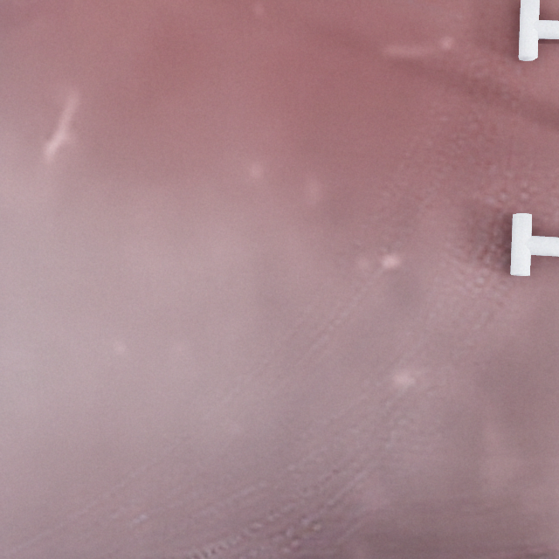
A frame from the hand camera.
**Question:** How far is it from point (520, 37) over to point (557, 31), in centimeters? Return JSON.
**Answer:** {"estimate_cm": 0.8}

**Question:** I need the actual distance from point (523, 3) to point (557, 24), not the on-screen one. (Unit: centimeters) Return JSON.
**Answer:** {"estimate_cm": 0.9}

**Question:** Estimate the distance between the camera and point (520, 37). (Unit: centimeters) Return JSON.
**Answer:** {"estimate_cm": 15.9}

